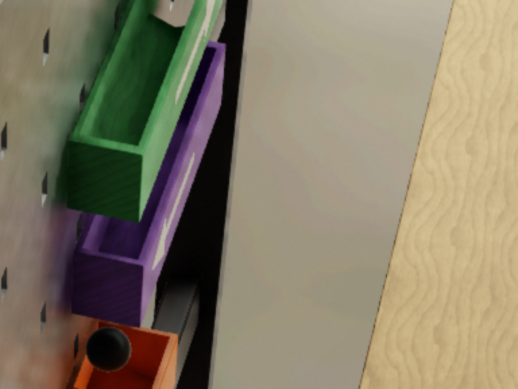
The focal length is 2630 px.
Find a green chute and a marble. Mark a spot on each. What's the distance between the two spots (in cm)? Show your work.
Green chute: at (99, 174), depth ≈ 95.6 cm
Marble: at (113, 346), depth ≈ 103.3 cm
Gap across the image ≈ 6.7 cm
Depth gap = 103.3 − 95.6 = 7.7 cm
Total distance = √(gap across the image² + depth gap²) = √(6.7² + 7.7²) = 10.2 cm
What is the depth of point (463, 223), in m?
1.20
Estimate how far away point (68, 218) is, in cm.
98.5
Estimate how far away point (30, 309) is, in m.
0.95
